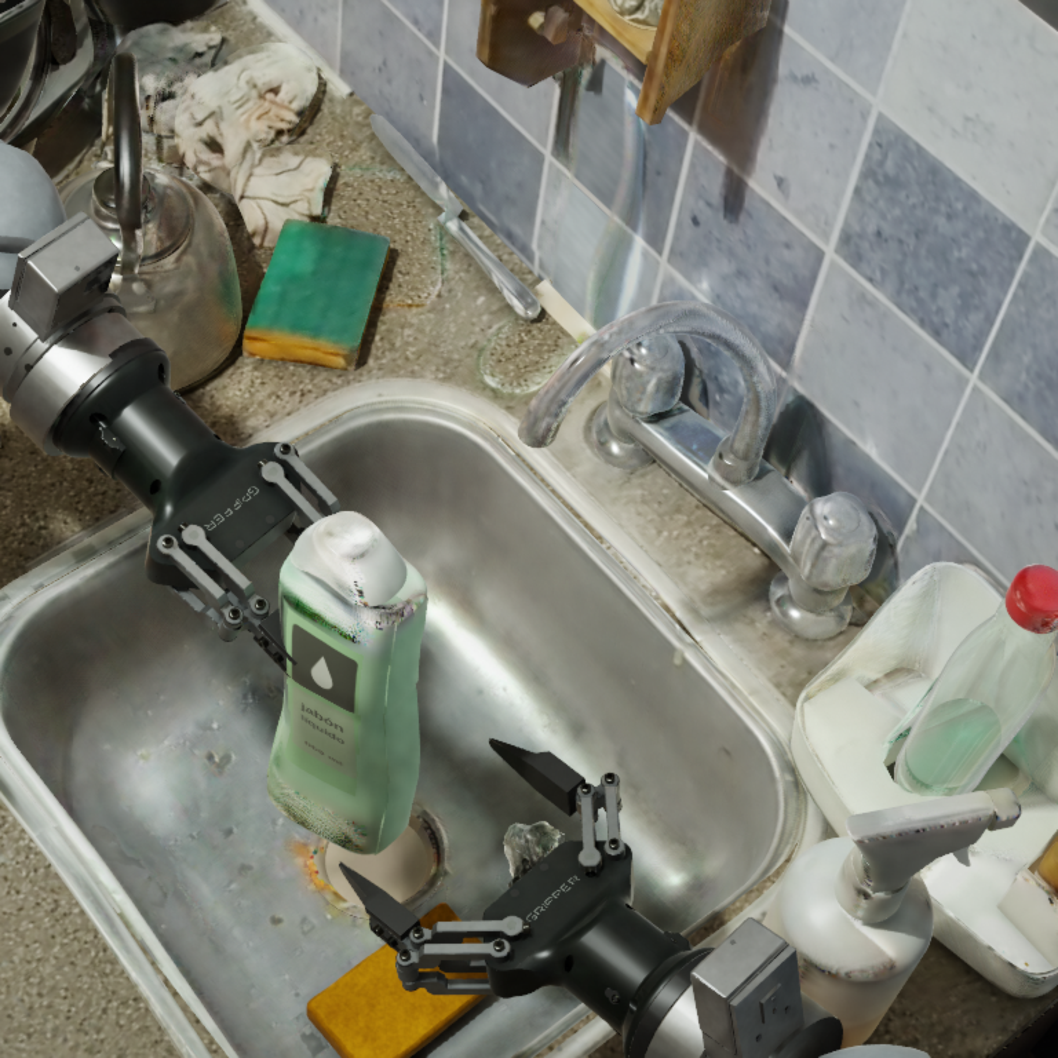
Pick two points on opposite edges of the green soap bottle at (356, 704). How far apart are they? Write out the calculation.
Physical span ≈ 6.6 cm
Edges: (284, 700), (417, 708)
Span in the image = √((417 - 284)² + (708 - 700)²) = 133 px
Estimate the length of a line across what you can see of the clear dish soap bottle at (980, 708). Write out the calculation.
Physical span ≈ 5.4 cm
Edges: (935, 681), (1018, 731)
Span in the image = √((1018 - 935)² + (731 - 681)²) = 97 px
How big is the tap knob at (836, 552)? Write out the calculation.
Physical span ≈ 5.5 cm
Edges: (819, 497), (846, 585)
Span in the image = √((846 - 819)² + (585 - 497)²) = 92 px
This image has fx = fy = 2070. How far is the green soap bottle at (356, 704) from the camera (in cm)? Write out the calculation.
Depth = focal length · physical span / span in the image = 2070 · 6.6 / 133 = 102.7 cm
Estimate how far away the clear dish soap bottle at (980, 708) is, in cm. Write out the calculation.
Depth = focal length · physical span / span in the image = 2070 · 5.4 / 97 = 115.2 cm
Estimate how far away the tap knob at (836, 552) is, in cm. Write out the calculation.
Depth = focal length · physical span / span in the image = 2070 · 5.5 / 92 = 123.8 cm
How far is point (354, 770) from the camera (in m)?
1.05
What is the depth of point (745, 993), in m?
0.85
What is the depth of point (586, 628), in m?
1.34
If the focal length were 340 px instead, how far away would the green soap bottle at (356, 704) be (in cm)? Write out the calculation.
Depth = focal length · physical span / span in the image = 340 · 6.6 / 133 = 16.9 cm
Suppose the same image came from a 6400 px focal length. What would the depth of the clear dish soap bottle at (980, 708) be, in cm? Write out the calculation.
Depth = focal length · physical span / span in the image = 6400 · 5.4 / 97 = 356.3 cm
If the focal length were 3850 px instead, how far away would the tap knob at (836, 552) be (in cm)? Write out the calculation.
Depth = focal length · physical span / span in the image = 3850 · 5.5 / 92 = 230.2 cm
